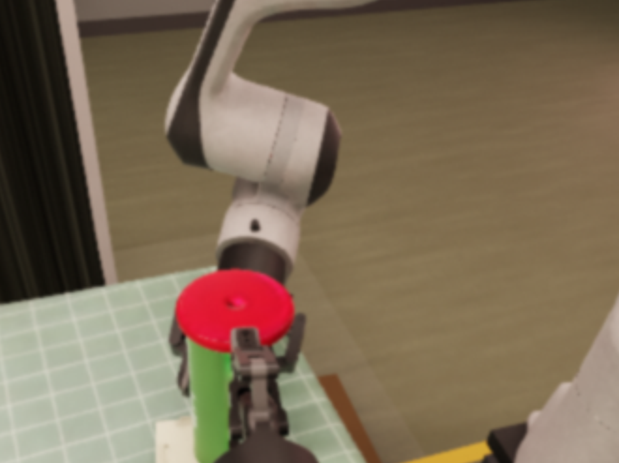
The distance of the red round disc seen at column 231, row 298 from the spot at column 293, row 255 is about 18.7 cm.
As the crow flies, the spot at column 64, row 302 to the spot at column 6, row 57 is 78.0 cm.
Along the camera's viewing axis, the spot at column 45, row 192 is 160.8 cm out.
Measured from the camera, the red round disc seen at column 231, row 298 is 53.9 cm away.
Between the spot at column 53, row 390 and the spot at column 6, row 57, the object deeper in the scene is the spot at column 6, row 57.
